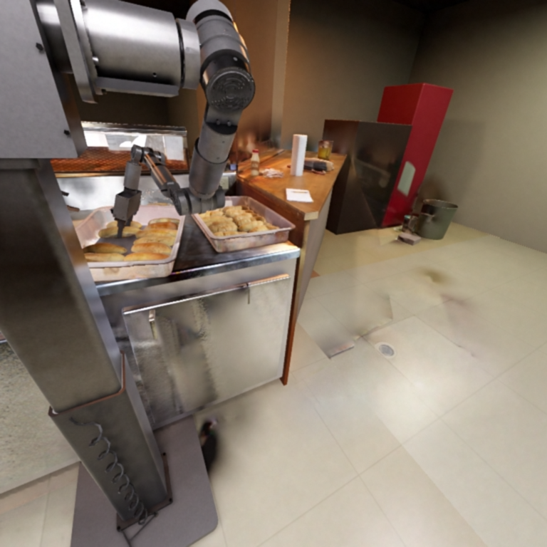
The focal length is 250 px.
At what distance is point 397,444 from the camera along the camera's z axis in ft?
4.167

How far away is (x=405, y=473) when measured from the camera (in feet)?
3.811

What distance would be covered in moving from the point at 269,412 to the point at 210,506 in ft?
1.538

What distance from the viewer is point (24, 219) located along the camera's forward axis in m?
0.399

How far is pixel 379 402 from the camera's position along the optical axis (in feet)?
4.789

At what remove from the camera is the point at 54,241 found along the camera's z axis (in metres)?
0.433

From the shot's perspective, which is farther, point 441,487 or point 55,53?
point 441,487

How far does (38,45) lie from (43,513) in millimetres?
1506

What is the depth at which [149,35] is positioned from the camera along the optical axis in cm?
38.0

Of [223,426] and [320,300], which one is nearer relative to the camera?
[223,426]

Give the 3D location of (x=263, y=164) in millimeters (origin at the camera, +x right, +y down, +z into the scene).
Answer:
(-80, -848, 1956)

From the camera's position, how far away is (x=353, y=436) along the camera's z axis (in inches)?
50.77

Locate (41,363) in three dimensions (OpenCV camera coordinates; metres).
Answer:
(-0.479, 0.186, 0.521)

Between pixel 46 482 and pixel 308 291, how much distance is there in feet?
6.467

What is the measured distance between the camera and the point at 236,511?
40.01 inches

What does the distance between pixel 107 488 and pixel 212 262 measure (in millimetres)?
787

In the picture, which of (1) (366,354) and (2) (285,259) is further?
(1) (366,354)
